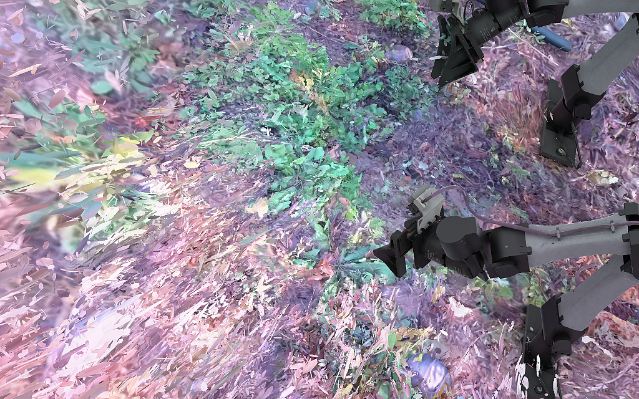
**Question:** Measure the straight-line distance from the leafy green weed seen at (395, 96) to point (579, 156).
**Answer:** Measured in 3D, the distance from the leafy green weed seen at (395, 96) to point (579, 156) is 1.4 ft.

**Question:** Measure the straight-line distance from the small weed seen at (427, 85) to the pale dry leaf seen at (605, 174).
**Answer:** Measured in 3D, the distance from the small weed seen at (427, 85) to the pale dry leaf seen at (605, 174) is 1.6 ft.

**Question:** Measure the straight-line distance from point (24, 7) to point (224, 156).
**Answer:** Measured in 3D, the distance from point (24, 7) to point (224, 156) is 1.5 ft.

